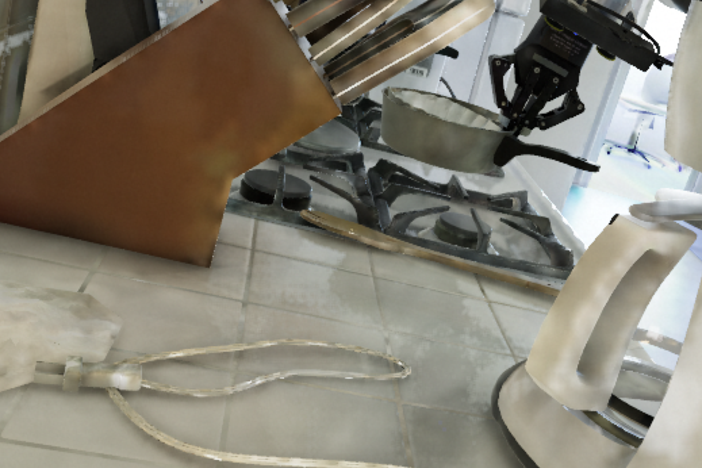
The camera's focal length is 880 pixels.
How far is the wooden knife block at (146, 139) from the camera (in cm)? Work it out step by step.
Actual size ≈ 15.6 cm
Edges: (99, 69), (216, 244)
Size in the image = √((216 − 99)² + (244 − 69)²) = 211 px
Depth = focal length × actual size / size in the image = 880 × 15.6 / 211 = 65.1 cm
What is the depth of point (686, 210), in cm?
49.7
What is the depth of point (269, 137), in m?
0.678
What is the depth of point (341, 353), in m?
0.640
